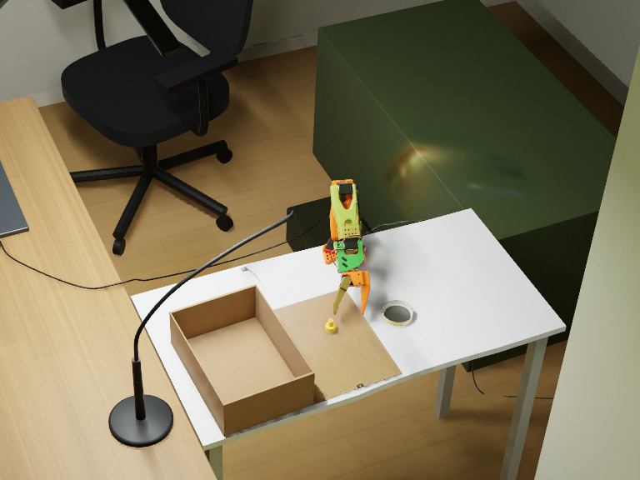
Question: Which one is farther, camera-wise: the spot at pixel 419,87 or the empty brown cardboard box located at 291,362?
Answer: The spot at pixel 419,87, it's more distant.

Question: Calculate the distance from the empty brown cardboard box located at 291,362 to the round tin jar lid located at 402,312.
Answer: Approximately 0.33 m.

Question: Give the range difference of the spot at pixel 597,122 relative to the spot at pixel 639,59.
Answer: by 2.13 m

Question: distance from camera to the round tin jar lid located at 402,312?
Answer: Depth: 3.09 m.

Question: Which of the spot at pixel 628,244 or the spot at pixel 143,204 is the shorter distance from the camera?
Answer: Pretty sure it's the spot at pixel 628,244.

Question: Distance from camera to the spot at pixel 494,72: does it exceed 3 m? Answer yes or no.
Answer: yes

Question: I want to know how far the spot at pixel 191,196 is from the camera.
Answer: Around 4.36 m.

Question: Distance of the spot at pixel 639,59 relative to the spot at pixel 494,72?
Answer: Straight line: 2.33 m.

